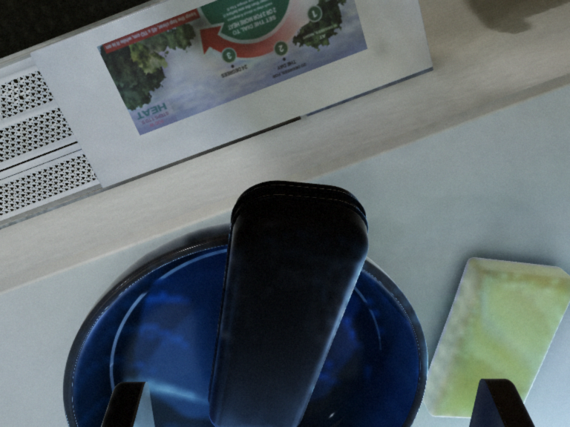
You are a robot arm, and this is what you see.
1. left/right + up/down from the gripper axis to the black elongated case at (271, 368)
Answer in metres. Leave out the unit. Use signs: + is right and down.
[-0.013, 0.088]
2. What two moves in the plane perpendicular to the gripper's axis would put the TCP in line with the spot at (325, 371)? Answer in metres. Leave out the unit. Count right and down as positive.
[0.019, 0.145]
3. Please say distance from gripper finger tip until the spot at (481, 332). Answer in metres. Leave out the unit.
0.236
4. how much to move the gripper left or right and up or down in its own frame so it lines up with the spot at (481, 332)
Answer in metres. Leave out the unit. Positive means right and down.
[0.117, 0.123]
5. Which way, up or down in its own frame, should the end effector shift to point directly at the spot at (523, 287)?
down
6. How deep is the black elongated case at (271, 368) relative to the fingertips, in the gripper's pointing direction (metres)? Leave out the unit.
0.095
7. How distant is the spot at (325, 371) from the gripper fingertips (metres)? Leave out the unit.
0.212
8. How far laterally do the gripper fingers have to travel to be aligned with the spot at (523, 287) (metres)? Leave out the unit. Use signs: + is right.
0.139
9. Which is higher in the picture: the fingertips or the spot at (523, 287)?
the spot at (523, 287)
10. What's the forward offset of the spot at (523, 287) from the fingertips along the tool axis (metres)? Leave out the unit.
0.169
